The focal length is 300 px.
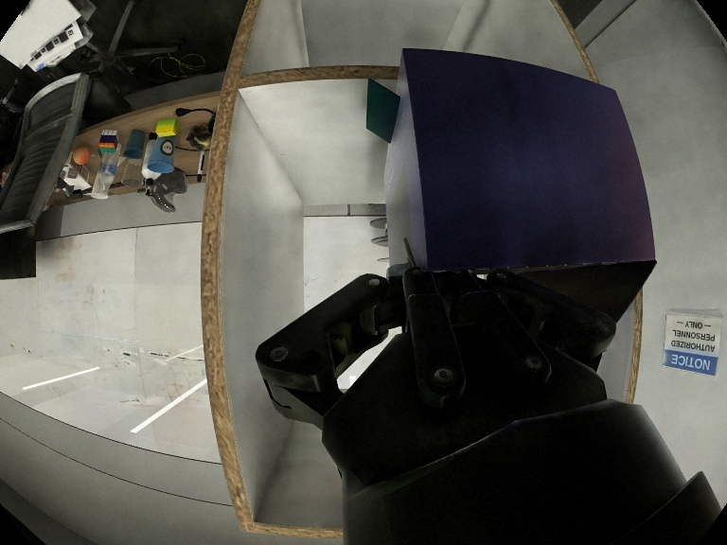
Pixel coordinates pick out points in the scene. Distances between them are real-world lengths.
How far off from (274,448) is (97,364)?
170.5 centimetres

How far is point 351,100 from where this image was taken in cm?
18.1

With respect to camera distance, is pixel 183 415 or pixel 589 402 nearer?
pixel 589 402

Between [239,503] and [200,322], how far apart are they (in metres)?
1.256

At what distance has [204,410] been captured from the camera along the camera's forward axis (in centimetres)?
117.8

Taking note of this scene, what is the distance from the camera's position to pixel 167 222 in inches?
47.65

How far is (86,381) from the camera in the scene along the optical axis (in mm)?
1102

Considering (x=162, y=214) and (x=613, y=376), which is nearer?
(x=613, y=376)

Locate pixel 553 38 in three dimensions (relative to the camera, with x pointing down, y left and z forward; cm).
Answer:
(-24.8, -20.1, 19.8)

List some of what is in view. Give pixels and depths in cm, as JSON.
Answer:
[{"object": "chair", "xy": [72, 105], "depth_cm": 52.1}, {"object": "dark blue box", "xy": [471, 172], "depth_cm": 10.6}, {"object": "water bottle", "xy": [109, 158], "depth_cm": 68.9}, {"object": "teal cup", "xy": [135, 136], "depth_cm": 67.2}]

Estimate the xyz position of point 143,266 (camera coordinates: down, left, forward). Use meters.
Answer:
(-0.030, 1.087, 1.186)

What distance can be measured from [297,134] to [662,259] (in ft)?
4.540

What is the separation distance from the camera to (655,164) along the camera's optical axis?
2.432 feet

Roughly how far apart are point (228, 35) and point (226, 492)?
233.6 cm

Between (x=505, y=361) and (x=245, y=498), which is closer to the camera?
(x=505, y=361)

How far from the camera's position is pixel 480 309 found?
88 millimetres

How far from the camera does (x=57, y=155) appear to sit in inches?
18.77

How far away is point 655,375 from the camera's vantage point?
2.486ft
